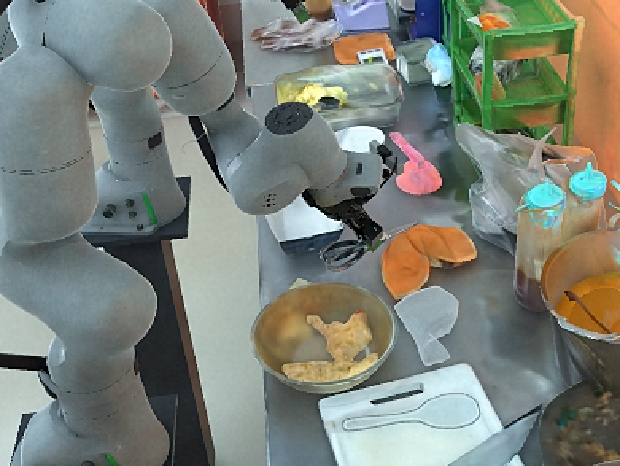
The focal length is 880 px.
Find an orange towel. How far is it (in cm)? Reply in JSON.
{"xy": [407, 247], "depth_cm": 162.4}
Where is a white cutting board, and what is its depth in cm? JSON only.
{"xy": [375, 463], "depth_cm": 126.6}
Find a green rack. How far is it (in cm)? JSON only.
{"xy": [550, 32], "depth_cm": 160.0}
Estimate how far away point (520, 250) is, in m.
1.48
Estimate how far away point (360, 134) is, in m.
1.96
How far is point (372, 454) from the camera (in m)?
1.28
